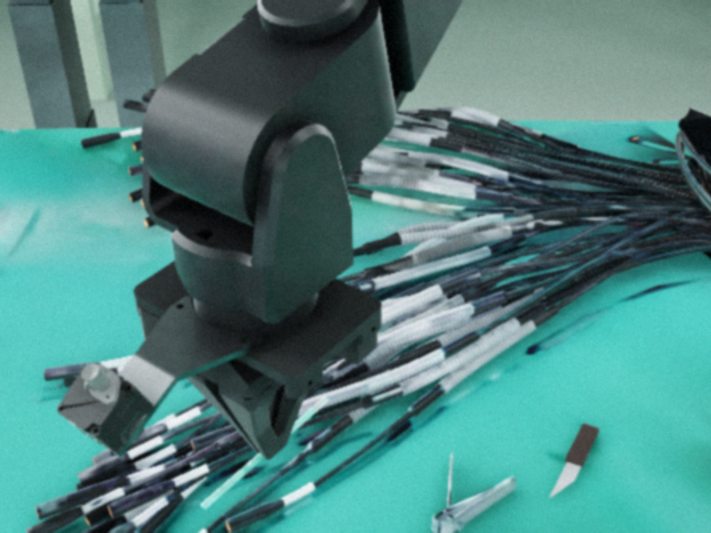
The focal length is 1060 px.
Estimate the distance that separates the spot at pixel (310, 128) and the cables at pixel (462, 231). Give it in meters. Digits only.

0.365

Find the distance between the pale green stick at pixel (254, 460) and the camera. Give it in meters. Digits only.

0.539

Judging from the image, how far is the spot at pixel (43, 17) from the small craft knife at pixel (572, 464) in meters? Digits only.

0.770

What's the range from the camera to the cables at pixel (462, 231) in meters? Digits only.

0.765

